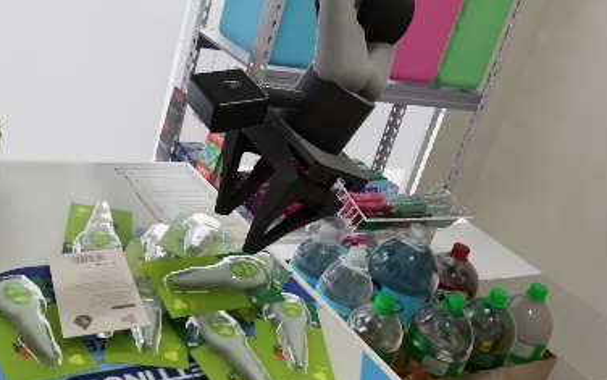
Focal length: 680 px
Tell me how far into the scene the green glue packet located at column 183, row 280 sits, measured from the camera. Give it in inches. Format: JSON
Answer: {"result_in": 20.7}
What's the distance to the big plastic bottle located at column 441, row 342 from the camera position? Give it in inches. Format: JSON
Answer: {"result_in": 71.4}
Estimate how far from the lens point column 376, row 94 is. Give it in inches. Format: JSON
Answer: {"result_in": 19.3}
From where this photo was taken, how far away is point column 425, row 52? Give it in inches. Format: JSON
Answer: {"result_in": 80.9}
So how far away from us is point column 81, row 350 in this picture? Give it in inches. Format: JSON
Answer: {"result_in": 18.6}
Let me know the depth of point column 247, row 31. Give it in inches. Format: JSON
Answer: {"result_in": 71.6}
